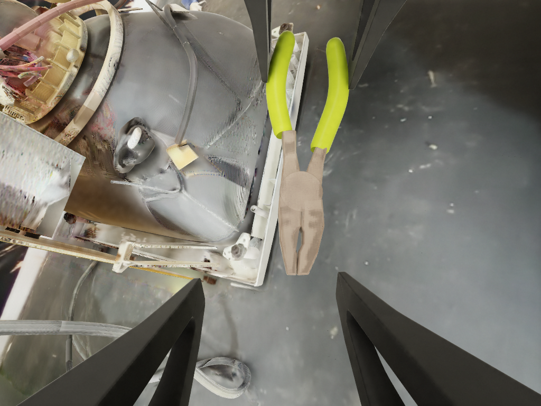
camera depth of the green handled pliers @ column 302, row 218 (centimetres) = 13.4
depth reading for the pink wire @ column 26, row 29 (centimetres) = 15.6
additional distance the spot at pixel column 226, row 120 beyond the thick grey cable @ column 94, row 329 (centimetres) = 9.2
